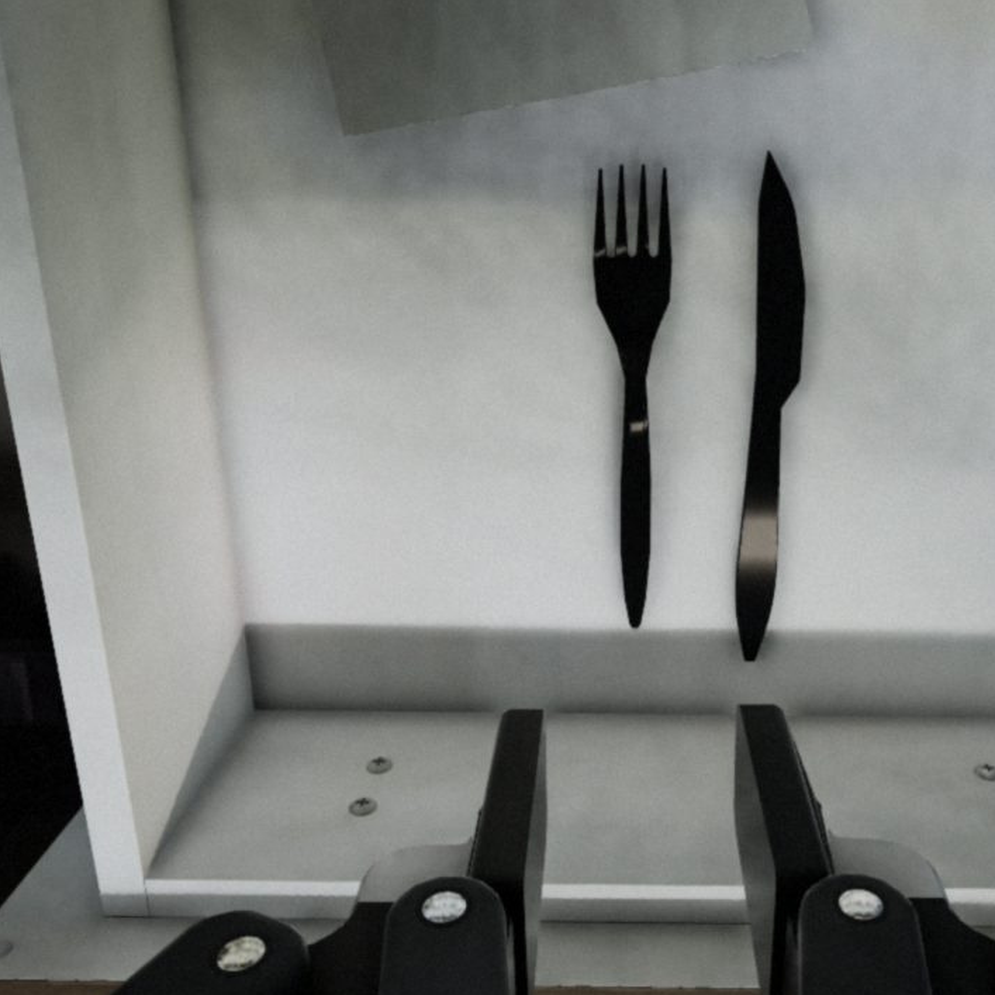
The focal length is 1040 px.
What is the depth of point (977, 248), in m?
0.310
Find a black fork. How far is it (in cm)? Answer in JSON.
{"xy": [645, 280], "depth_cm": 31.1}
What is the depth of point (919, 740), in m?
0.346
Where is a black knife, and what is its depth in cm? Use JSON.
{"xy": [781, 334], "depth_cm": 31.4}
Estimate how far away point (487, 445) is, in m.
0.330
